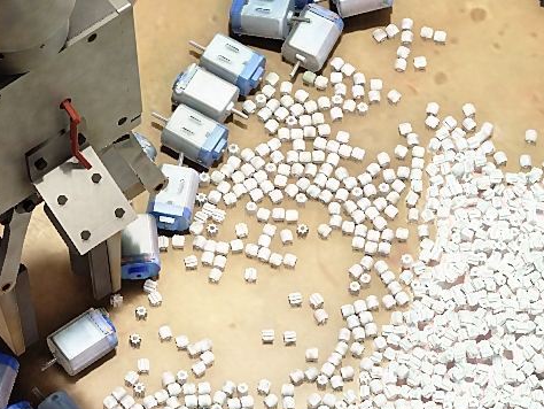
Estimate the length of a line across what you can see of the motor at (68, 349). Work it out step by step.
Physical size ≈ 3.6 cm
Opposite edges: (40, 369), (111, 322)
Size in pixels = sqrt((111 - 40)^2 + (369 - 322)^2) = 85 px
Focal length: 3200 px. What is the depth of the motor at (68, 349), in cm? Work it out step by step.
Distance = focal length * physical size / size in pixels = 3200 * 3.6 / 85 = 135.5 cm
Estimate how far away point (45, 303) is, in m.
1.370
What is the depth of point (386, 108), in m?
1.410
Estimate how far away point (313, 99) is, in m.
1.411
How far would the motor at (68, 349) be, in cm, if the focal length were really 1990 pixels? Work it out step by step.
Distance = focal length * physical size / size in pixels = 1990 * 3.6 / 85 = 84.3 cm
